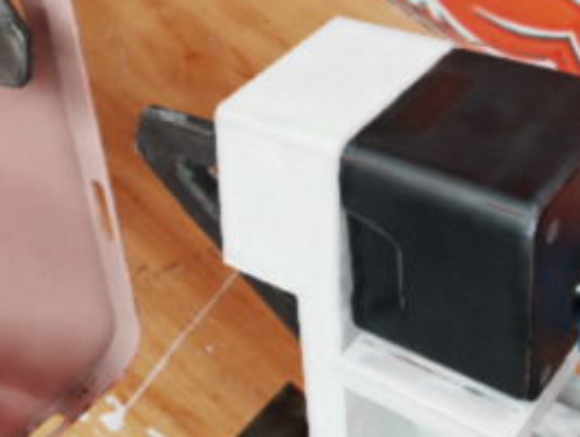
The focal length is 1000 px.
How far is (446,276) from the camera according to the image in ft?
0.385

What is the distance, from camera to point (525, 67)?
12.7cm

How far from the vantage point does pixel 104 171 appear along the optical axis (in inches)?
10.13

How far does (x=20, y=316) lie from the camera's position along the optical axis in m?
0.262

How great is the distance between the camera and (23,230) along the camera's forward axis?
252 mm

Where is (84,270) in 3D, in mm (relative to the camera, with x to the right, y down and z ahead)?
(-57, 14, 277)

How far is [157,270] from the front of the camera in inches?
20.40

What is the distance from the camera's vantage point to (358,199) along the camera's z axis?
0.119m

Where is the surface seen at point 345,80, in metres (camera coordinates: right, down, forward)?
(0.007, -0.018, 0.129)

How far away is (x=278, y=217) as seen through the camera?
12.9cm

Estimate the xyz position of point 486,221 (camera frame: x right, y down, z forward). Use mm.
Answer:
(21, 0, 109)

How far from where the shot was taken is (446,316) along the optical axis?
0.398 feet
